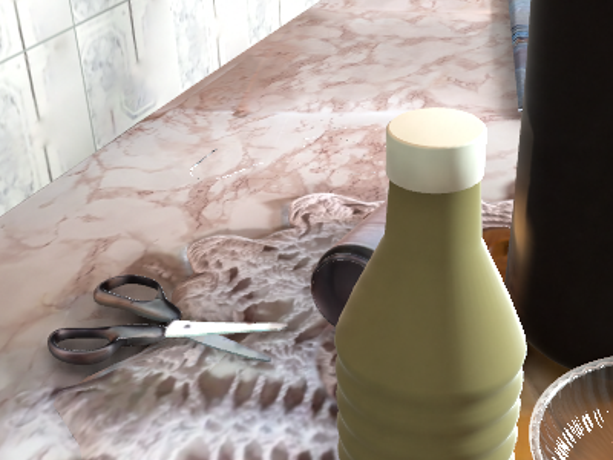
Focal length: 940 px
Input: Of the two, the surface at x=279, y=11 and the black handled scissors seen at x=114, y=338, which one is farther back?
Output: the surface at x=279, y=11
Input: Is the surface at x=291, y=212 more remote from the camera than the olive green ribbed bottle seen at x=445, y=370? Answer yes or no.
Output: yes
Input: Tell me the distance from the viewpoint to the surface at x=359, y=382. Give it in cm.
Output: roughly 29 cm
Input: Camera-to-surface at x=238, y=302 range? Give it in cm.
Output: roughly 52 cm
